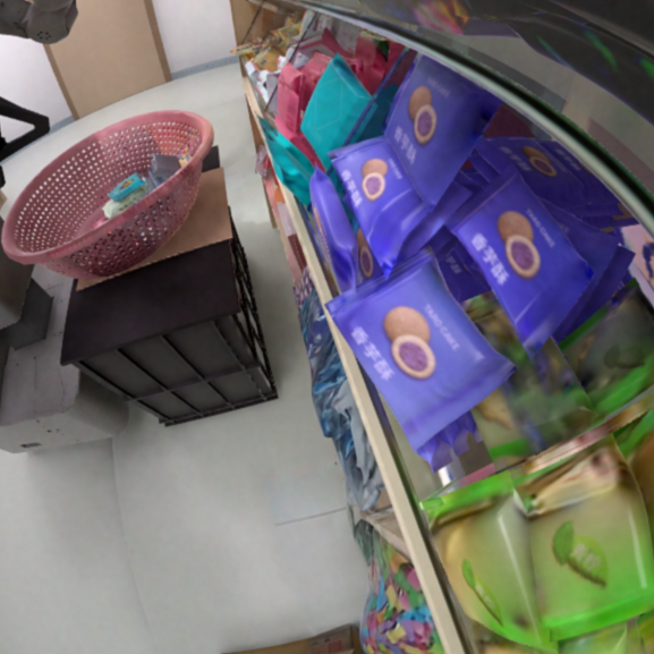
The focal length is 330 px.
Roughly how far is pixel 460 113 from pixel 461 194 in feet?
0.142

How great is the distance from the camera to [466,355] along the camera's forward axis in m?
0.133

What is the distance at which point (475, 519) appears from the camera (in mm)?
102

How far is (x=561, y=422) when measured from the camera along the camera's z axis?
0.367ft

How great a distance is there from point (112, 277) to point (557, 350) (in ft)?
1.881

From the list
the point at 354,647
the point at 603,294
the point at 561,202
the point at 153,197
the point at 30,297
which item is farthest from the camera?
the point at 30,297

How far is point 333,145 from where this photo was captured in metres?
0.203

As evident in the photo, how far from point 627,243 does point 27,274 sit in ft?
2.984

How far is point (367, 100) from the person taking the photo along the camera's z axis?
17.5 centimetres

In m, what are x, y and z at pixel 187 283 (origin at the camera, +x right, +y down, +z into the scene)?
(-0.201, -0.061, 0.446)

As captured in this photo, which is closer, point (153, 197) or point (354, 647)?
point (153, 197)

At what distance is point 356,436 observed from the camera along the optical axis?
35.2cm

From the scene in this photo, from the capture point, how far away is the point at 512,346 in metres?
0.137

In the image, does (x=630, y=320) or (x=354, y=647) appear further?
(x=354, y=647)

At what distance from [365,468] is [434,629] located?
0.242m

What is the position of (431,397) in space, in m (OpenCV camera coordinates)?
(0.047, 0.032, 0.142)

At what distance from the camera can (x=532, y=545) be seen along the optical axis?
0.289 ft
